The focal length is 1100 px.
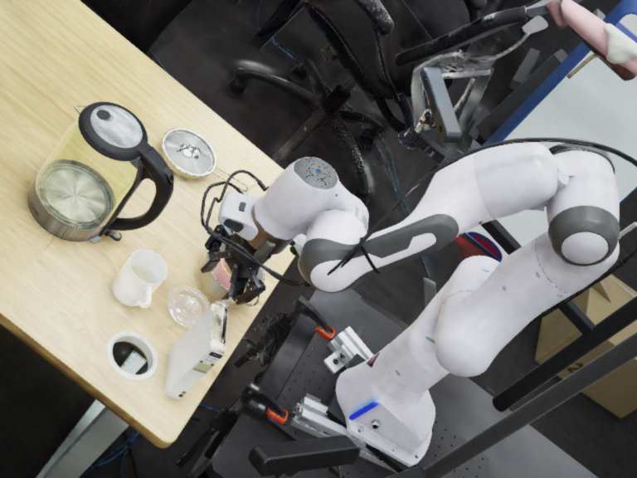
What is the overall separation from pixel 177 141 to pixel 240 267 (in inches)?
17.02

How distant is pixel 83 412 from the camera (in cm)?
265.5

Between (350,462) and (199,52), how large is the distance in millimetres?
2340

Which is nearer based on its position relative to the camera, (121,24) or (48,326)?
(48,326)

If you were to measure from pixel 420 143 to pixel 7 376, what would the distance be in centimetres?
113.2

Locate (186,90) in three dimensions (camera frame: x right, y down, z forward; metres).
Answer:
(-0.283, -0.316, 2.355)

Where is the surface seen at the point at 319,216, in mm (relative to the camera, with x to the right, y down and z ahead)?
(2, -37, 1771)

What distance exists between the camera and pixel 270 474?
1.482 metres

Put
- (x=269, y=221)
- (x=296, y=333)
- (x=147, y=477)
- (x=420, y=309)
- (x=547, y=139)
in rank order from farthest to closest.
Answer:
(x=420, y=309) > (x=147, y=477) > (x=296, y=333) > (x=269, y=221) > (x=547, y=139)

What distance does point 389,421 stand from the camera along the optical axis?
2.065m

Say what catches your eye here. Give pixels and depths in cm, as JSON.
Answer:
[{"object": "electric kettle", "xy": [114, 138], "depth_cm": 182.0}, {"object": "white mug", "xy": [134, 280], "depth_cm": 189.0}, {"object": "office chair", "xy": [396, 66], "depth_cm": 334.3}, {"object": "narrow box", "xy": [193, 354], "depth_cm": 182.8}, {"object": "steel lid", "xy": [179, 146], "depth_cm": 220.4}]

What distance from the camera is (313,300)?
231.2 cm

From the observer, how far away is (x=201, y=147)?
224.4cm

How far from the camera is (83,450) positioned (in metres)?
2.267

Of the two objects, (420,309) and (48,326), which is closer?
(48,326)

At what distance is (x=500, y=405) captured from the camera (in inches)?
94.86

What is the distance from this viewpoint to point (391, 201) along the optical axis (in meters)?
3.791

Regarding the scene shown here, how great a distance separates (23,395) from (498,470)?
3.648 ft
